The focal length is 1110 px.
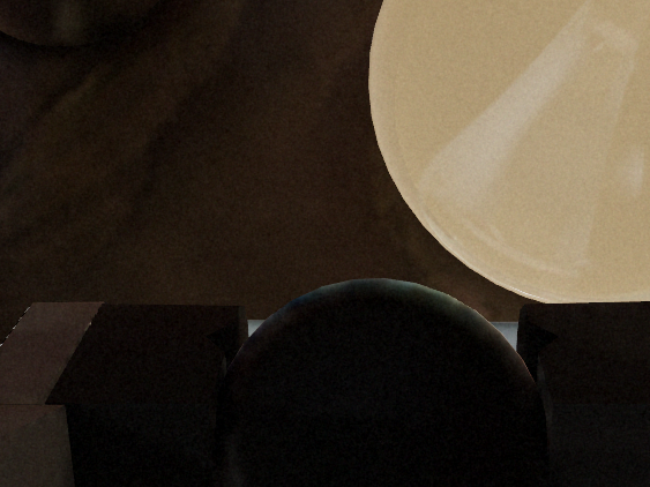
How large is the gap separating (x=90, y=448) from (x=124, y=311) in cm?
1.3

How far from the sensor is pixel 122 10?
19.0 cm

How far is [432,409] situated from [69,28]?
141 millimetres

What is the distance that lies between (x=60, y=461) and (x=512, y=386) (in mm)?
26

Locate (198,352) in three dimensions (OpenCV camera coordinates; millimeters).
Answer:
(-8, 7, 70)

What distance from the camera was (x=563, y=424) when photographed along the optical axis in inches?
2.49

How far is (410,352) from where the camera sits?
0.07 metres

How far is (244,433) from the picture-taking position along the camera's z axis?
0.213 ft

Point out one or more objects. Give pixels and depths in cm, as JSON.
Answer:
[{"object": "round cream perfume bottle", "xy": [630, 96], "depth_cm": 14.4}]

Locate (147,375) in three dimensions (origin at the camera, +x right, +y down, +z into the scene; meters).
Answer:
(-0.011, 0.008, 0.067)

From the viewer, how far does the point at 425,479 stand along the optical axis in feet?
0.21

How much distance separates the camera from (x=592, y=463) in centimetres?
6.4

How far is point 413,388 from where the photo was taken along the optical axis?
0.214 ft

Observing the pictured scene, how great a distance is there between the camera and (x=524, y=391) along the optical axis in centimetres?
6.5
